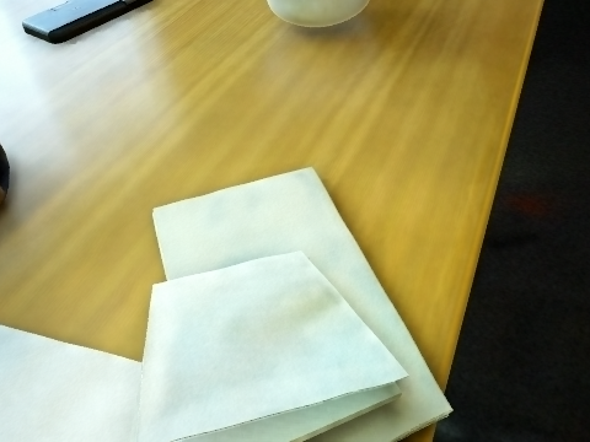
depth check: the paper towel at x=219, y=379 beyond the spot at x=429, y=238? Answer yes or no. no
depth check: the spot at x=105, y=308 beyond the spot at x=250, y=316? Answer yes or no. yes
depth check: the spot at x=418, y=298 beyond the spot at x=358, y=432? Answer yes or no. yes
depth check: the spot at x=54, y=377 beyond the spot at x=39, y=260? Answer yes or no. no
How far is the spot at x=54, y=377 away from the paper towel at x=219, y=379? 10.7 cm
